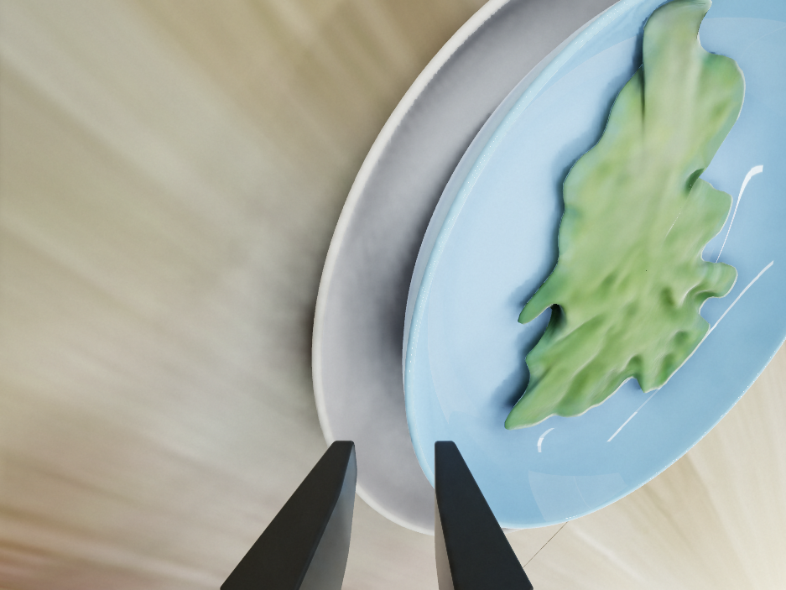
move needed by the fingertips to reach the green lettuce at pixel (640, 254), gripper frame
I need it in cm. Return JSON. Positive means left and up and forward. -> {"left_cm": -8.4, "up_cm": 1.0, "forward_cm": 8.1}
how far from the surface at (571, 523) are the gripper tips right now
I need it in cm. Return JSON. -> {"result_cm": 23.0}
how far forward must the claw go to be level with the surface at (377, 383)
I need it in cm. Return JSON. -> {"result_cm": 5.0}
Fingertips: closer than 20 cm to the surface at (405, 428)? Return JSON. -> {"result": true}
